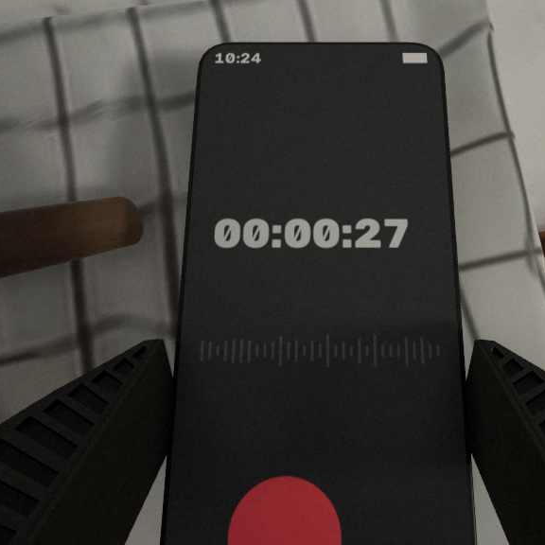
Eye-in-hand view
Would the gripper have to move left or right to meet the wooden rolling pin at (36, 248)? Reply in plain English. It's left for the wooden rolling pin at (36, 248).
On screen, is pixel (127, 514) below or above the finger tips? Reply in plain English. Pixel (127, 514) appears below the finger tips in the picture.
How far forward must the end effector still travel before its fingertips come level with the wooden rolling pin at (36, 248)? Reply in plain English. Around 3.6 cm forward.
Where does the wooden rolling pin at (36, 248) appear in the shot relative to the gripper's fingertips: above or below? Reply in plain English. The wooden rolling pin at (36, 248) appears above the gripper's fingertips in the shot.
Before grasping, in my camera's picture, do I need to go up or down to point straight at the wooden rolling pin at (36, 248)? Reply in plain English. Up, in the image.
